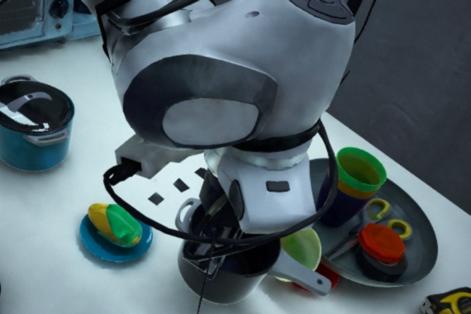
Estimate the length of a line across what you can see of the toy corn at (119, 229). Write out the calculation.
Actual size ≈ 7.8 cm
Edge pixels: (94, 204), (134, 244)
Size in the image = √((134 - 94)² + (244 - 204)²) = 57 px
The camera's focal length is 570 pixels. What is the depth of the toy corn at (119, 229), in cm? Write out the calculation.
Depth = focal length · actual size / size in the image = 570 · 7.8 / 57 = 78.0 cm
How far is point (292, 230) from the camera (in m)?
0.440
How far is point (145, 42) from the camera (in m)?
0.393
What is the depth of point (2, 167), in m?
0.821
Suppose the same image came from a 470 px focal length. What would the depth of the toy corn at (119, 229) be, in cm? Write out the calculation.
Depth = focal length · actual size / size in the image = 470 · 7.8 / 57 = 64.3 cm
